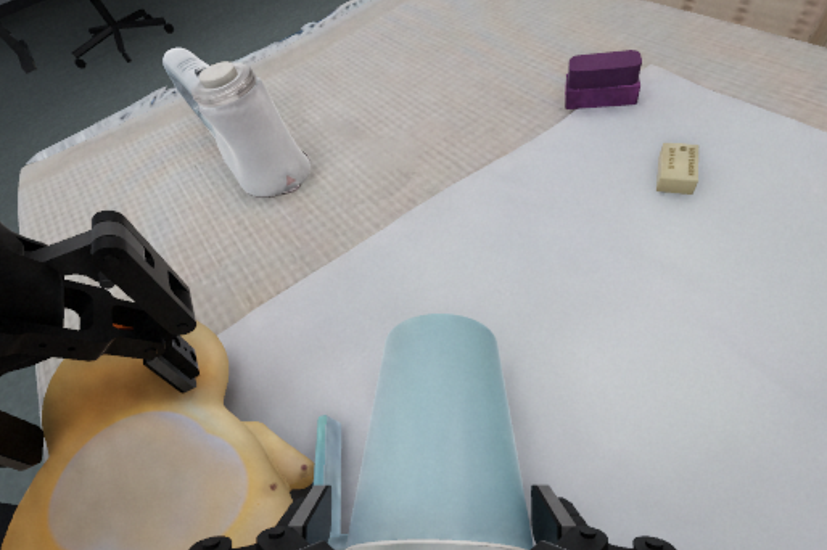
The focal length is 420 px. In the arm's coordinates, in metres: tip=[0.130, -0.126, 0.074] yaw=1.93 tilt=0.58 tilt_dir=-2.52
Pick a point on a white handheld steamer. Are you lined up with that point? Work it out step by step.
White handheld steamer: pixel (229, 119)
Where the gripper would land: (444, 513)
Error right in the picture ≈ -0.161 m
Error up in the picture ≈ 0.279 m
Picture right, in the arm's axes = (cos(yaw), sin(yaw)) = (cos(1.93), sin(1.93)) = (-0.352, 0.936)
Picture up, in the arm's axes = (-sin(yaw), cos(yaw)) = (-0.936, -0.352)
Move = error right × picture right + error up × picture up = -0.161 × (-0.352, 0.936) + 0.279 × (-0.936, -0.352) = (-0.204, -0.249) m
Target = tip + move = (0.130, -0.126) + (-0.204, -0.249) = (-0.074, -0.375) m
Distance to move = √((-0.204)² + (-0.249)²) = 0.322 m
Lined up (within 0.02 m)? 0.322 ≥ 0.02, so no
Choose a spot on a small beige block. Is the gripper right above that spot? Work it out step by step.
Small beige block: pixel (678, 179)
Where the gripper would land: (444, 513)
Error right in the picture ≈ 0.179 m
Error up in the picture ≈ 0.209 m
Picture right, in the arm's axes = (cos(yaw), sin(yaw)) = (cos(1.93), sin(1.93)) = (-0.352, 0.936)
Picture up, in the arm's axes = (-sin(yaw), cos(yaw)) = (-0.936, -0.352)
Move = error right × picture right + error up × picture up = 0.179 × (-0.352, 0.936) + 0.209 × (-0.936, -0.352) = (-0.259, 0.094) m
Target = tip + move = (0.130, -0.126) + (-0.259, 0.094) = (-0.129, -0.032) m
Distance to move = √((-0.259)² + 0.094²) = 0.276 m
Lined up (within 0.02 m)? 0.276 ≥ 0.02, so no
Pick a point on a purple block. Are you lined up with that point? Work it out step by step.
Purple block: pixel (596, 90)
Where the gripper would land: (444, 513)
Error right in the picture ≈ 0.148 m
Error up in the picture ≈ 0.331 m
Picture right, in the arm's axes = (cos(yaw), sin(yaw)) = (cos(1.93), sin(1.93)) = (-0.352, 0.936)
Picture up, in the arm's axes = (-sin(yaw), cos(yaw)) = (-0.936, -0.352)
Move = error right × picture right + error up × picture up = 0.148 × (-0.352, 0.936) + 0.331 × (-0.936, -0.352) = (-0.362, 0.022) m
Target = tip + move = (0.130, -0.126) + (-0.362, 0.022) = (-0.232, -0.104) m
Distance to move = √((-0.362)² + 0.022²) = 0.363 m
Lined up (within 0.02 m)? 0.363 ≥ 0.02, so no
